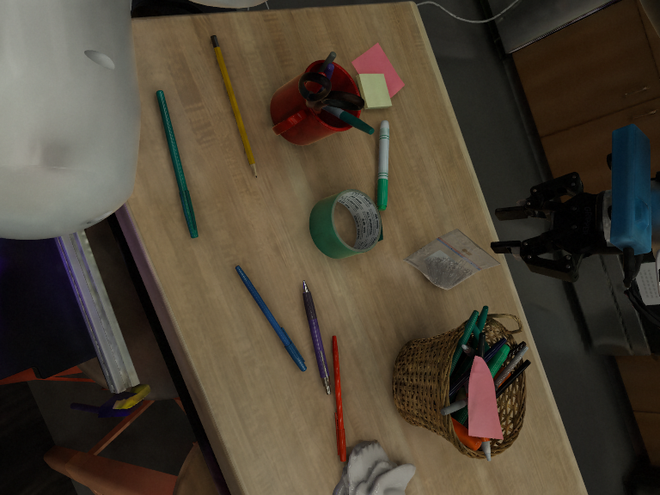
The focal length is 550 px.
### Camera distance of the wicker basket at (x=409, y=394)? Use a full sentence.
The camera sees the wicker basket at (x=409, y=394) at a depth of 70.9 centimeters.

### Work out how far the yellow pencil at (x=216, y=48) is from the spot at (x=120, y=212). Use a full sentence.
Going straight from the yellow pencil at (x=216, y=48) to the spot at (x=120, y=212) covers 23.0 centimeters.

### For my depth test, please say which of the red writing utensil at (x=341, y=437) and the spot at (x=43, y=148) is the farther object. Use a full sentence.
In terms of distance to the camera, between the red writing utensil at (x=341, y=437) and the spot at (x=43, y=148) the larger belongs to the red writing utensil at (x=341, y=437).

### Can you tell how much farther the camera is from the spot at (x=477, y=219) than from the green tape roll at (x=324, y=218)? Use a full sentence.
The camera's distance to the spot at (x=477, y=219) is greater than its distance to the green tape roll at (x=324, y=218) by 25.0 centimeters.

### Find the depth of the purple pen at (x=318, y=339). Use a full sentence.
Seen from the camera, the purple pen at (x=318, y=339) lies at a depth of 67.3 centimeters.

